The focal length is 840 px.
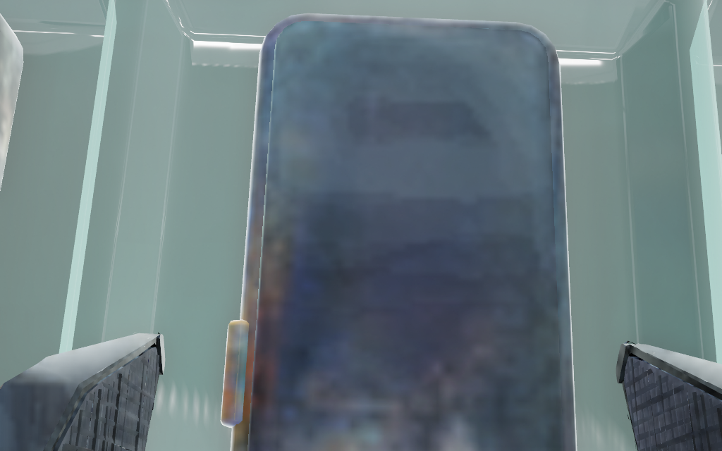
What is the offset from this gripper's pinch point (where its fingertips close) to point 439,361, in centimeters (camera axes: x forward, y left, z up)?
(0.8, -0.5, -0.6)

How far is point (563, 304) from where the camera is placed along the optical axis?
11.6 cm

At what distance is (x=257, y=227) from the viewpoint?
0.385ft

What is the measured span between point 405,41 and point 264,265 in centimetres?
4.0

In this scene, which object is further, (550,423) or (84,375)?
(550,423)

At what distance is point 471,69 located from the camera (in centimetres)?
12.6

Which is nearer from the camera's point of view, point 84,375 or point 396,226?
point 84,375

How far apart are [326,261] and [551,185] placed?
0.034 m

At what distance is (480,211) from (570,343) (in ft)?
0.072

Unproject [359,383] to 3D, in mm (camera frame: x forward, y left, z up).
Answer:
(113, 0, -21)

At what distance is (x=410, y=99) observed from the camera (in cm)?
12.5

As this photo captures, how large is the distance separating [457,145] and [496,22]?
0.021 m

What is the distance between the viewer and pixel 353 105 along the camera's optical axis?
4.90 inches

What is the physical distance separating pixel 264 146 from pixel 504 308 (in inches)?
1.61

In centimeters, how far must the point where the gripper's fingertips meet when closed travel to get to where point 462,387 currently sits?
1.4

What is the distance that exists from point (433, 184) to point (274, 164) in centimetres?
2.3

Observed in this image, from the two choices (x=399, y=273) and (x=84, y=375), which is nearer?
(x=84, y=375)

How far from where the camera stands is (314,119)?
4.83 inches

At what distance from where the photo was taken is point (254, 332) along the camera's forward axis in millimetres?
113

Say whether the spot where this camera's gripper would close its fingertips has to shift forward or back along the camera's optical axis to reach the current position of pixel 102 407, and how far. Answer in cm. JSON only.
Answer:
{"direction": "back", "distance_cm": 2.5}

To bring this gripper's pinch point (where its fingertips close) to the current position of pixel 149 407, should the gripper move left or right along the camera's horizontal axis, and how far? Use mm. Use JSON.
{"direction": "left", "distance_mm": 31}

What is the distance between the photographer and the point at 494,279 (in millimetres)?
117

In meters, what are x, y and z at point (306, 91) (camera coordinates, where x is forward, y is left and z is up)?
(0.124, 0.008, 0.020)

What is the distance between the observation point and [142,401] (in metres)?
0.097

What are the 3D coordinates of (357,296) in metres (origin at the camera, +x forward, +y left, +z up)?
(0.116, 0.001, -0.010)
